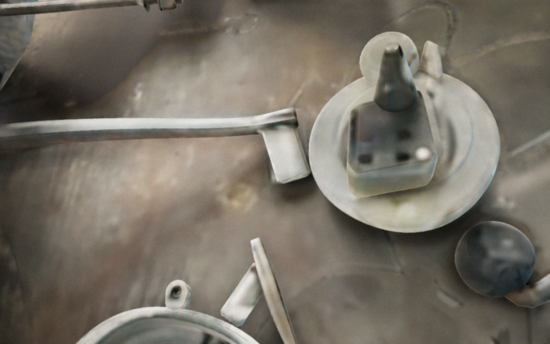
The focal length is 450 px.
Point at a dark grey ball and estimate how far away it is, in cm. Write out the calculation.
Position in the image: (505, 266)
Endpoints: (496, 297), (517, 229)
Apparent span = sqrt((517 - 496)^2 + (297 - 229)^2) = 71 px
Physical span: about 3.7 cm
Depth = focal length * physical span / apparent span = 450 * 3.7 / 71 = 23.5 cm
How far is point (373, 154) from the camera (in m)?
0.21
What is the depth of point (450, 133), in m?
0.24
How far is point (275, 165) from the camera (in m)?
0.29
